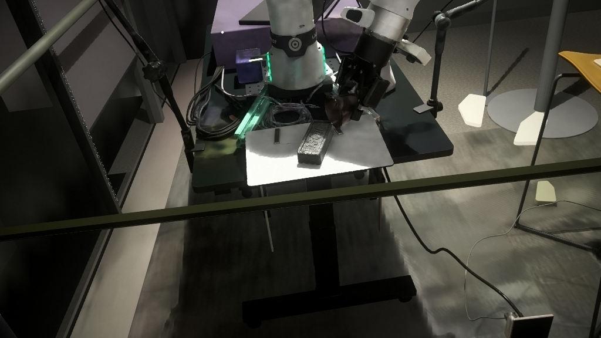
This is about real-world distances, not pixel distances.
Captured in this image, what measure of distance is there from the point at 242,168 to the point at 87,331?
40.84 inches

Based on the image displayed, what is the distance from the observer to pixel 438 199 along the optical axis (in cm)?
209.1

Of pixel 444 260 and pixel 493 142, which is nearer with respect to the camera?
pixel 444 260

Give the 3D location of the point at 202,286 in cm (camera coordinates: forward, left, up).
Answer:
(183.7, 37.0, -44.1)

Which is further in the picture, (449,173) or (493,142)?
(493,142)

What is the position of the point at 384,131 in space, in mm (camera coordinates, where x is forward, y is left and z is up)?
(1179, -202, 90)

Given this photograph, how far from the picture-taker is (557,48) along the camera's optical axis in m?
2.337

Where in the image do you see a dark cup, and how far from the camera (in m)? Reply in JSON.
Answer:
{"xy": [338, 117], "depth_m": 1.059}

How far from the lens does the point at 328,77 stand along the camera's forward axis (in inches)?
51.28

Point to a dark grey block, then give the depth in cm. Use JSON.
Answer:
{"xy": [316, 146], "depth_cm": 101.2}

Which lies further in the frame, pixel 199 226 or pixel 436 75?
pixel 199 226

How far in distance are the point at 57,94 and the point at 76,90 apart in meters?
0.120

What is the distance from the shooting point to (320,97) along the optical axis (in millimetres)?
1331

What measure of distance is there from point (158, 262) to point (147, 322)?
0.966ft

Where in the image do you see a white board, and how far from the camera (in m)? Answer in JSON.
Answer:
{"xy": [269, 158], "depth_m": 1.040}

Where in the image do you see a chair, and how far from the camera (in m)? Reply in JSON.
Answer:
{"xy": [583, 64], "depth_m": 1.351}

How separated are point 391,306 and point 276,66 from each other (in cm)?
91.7

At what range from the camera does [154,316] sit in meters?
1.743

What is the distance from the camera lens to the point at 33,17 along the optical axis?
1.650 meters

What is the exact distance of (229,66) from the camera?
1527mm

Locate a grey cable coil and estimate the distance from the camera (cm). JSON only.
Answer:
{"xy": [277, 110], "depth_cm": 127.0}

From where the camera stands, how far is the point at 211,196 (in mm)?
2289
